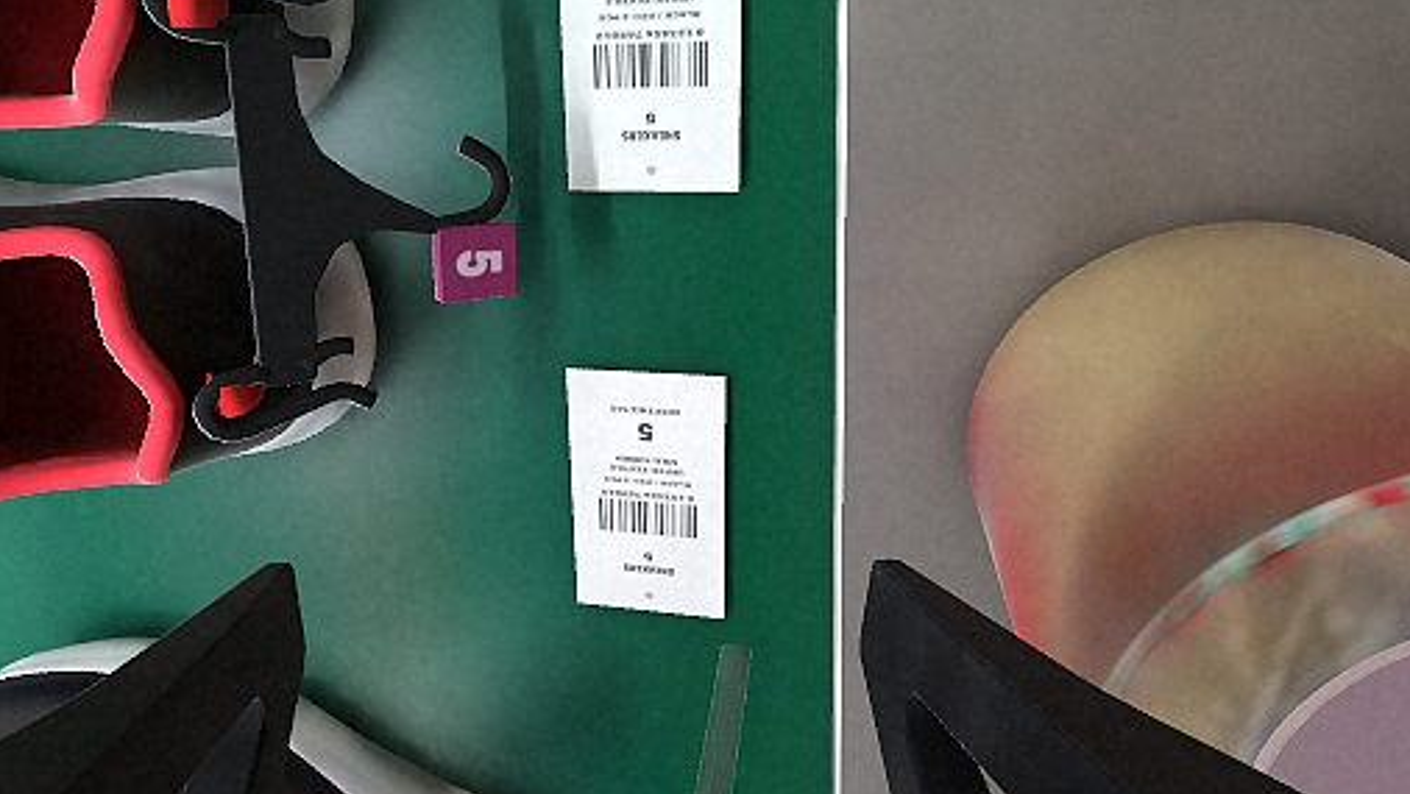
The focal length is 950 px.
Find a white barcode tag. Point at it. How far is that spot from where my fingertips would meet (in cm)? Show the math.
Where the fingertips would meet: pixel (583, 603), depth ≈ 11.2 cm
White barcode tag: pixel (659, 550), depth ≈ 29.0 cm
Forward = object depth − fingertip depth = 29.0 − 11.2 = 17.8 cm
Right of the fingertips ≈ 2.5 cm
Down from the fingertips ≈ 3.9 cm
Distance = √(forward² + right² + down²) = √(17.8² + 2.5² + 3.9²) = 18.4 cm
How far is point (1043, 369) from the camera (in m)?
0.199
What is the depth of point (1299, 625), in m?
0.120
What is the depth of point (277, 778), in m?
0.102
